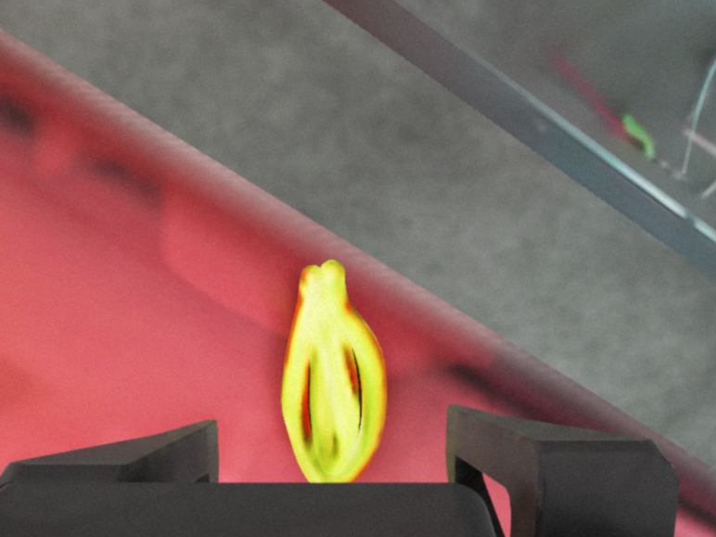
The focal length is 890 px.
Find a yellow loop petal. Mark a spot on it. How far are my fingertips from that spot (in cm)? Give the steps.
Where the fingertips would meet: pixel (332, 439), depth ≈ 20.4 cm
Yellow loop petal: pixel (331, 379), depth ≈ 23.0 cm
Ahead = object depth − fingertip depth = 23.0 − 20.4 = 2.6 cm
Right of the fingertips ≈ 0.0 cm
Down from the fingertips ≈ -0.9 cm
Distance = √(ahead² + right² + down²) = √(2.6² + 0.0² + (-0.9)²) = 2.8 cm
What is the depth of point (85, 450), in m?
0.145
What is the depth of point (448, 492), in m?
0.121
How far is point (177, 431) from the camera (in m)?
0.174
